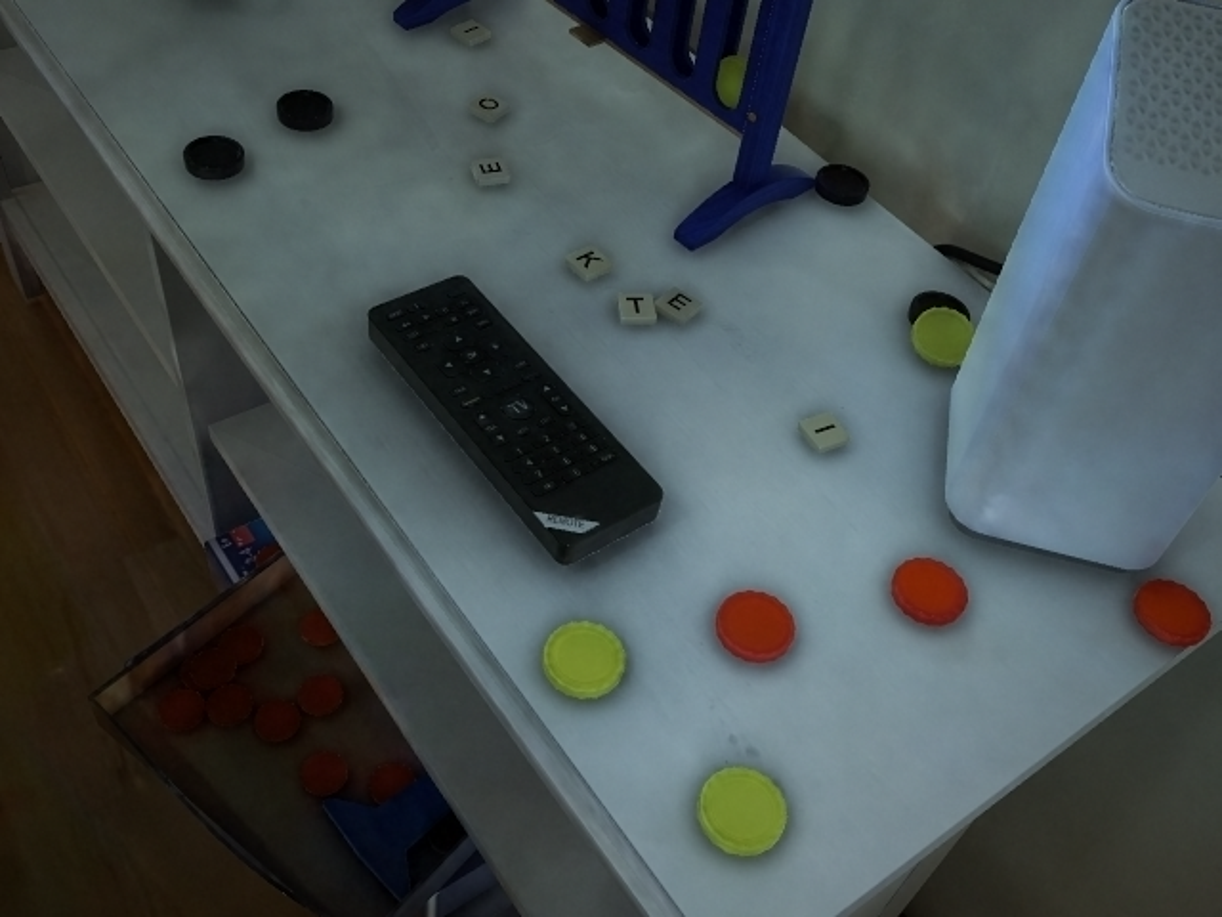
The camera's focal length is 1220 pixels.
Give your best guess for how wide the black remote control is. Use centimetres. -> 5.7
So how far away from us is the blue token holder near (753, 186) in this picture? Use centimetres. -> 66.9
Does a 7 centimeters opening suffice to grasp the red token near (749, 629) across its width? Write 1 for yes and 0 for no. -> 1
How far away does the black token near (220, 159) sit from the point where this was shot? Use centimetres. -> 65.6
